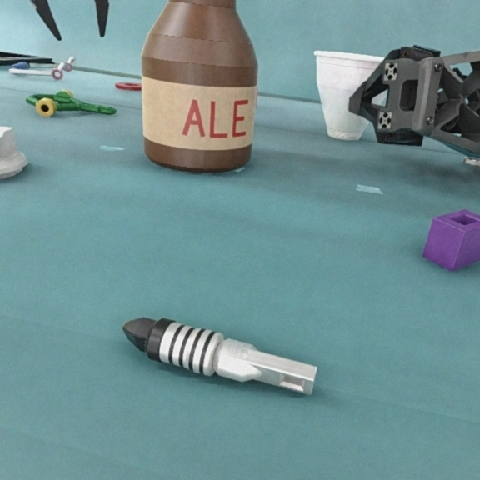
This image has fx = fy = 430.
Which is the more faraway one, the bottle or the striped plug?
Answer:
the bottle
Work out how long the striped plug is.
Answer:
0.054 m
Say the depth of the purple block.
Answer:
0.186 m
Checking: how far is the bottle at 187,69 from the purple block at 448,248?
Answer:
0.174 m
